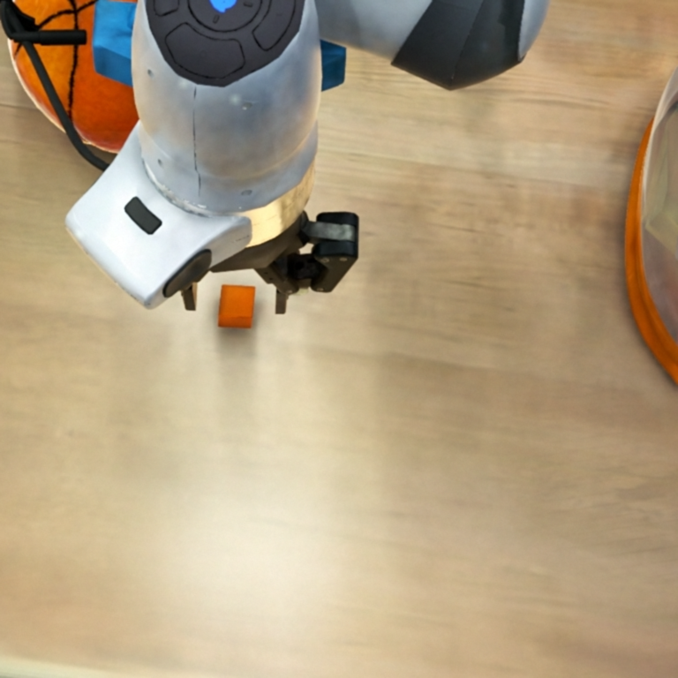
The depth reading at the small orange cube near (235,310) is 46.7 inches.
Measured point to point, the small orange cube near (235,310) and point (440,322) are 5.0 inches apart.
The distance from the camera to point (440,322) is 47.8 inches.
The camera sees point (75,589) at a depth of 45.0 inches.
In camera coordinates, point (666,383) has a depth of 47.5 inches.
